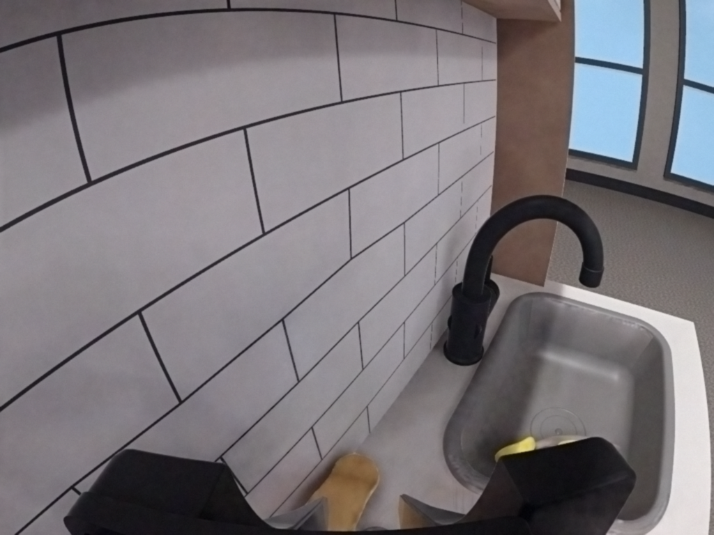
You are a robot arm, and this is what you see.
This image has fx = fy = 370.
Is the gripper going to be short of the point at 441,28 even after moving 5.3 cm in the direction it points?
yes
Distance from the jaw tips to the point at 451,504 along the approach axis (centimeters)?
4.6 cm from the fingertips.
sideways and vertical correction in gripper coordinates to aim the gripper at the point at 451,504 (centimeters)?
Move the gripper 5.8 cm to the right and 6.5 cm down.
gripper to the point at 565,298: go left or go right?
The point at 565,298? right.
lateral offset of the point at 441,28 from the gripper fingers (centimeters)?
Should be 4.9 cm to the right.
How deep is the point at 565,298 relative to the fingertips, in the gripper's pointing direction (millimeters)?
The point at 565,298: 227 mm.
